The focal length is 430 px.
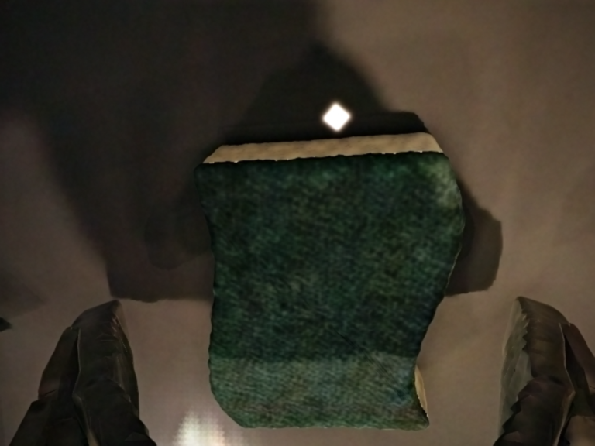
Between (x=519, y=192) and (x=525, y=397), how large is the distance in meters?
0.08

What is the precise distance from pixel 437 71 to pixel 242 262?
82 mm

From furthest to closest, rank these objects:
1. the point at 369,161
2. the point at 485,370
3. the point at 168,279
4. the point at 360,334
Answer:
the point at 485,370
the point at 168,279
the point at 360,334
the point at 369,161

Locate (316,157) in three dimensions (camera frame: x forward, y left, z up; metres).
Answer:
(0.119, -0.005, 0.018)

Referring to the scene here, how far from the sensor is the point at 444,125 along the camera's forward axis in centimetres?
13.8

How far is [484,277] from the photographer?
0.16 metres

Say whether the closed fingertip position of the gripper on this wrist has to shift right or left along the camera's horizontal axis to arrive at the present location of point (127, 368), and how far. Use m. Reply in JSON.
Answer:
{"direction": "left", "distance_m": 0.050}

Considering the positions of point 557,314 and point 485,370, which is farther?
point 485,370

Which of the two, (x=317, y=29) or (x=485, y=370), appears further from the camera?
(x=485, y=370)

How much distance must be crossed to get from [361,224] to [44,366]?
0.489 feet

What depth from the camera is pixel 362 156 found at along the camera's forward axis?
11.7cm

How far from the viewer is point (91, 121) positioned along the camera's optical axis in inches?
5.36

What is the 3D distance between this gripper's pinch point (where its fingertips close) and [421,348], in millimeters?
59

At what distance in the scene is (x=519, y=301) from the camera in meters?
0.13

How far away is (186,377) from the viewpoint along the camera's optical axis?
0.18 m

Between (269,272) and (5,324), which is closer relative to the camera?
(269,272)

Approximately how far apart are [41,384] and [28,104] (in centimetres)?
8.5

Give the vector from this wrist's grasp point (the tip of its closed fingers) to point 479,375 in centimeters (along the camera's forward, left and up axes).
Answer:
(3.7, -7.2, -3.7)

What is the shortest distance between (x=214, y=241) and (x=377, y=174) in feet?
0.17

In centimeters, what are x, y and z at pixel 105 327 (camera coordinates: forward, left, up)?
(11.2, 5.0, -2.7)

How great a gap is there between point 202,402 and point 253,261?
0.314 feet

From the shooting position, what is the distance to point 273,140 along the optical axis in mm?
140

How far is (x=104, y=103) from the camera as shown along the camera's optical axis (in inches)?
5.27

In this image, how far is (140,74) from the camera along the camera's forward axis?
0.13 metres

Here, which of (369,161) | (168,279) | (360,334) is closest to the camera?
(369,161)

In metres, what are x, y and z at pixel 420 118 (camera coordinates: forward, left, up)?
(0.137, -0.039, 0.033)

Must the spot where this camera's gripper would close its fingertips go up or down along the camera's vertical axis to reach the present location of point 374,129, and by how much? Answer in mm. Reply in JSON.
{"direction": "up", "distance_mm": 58}
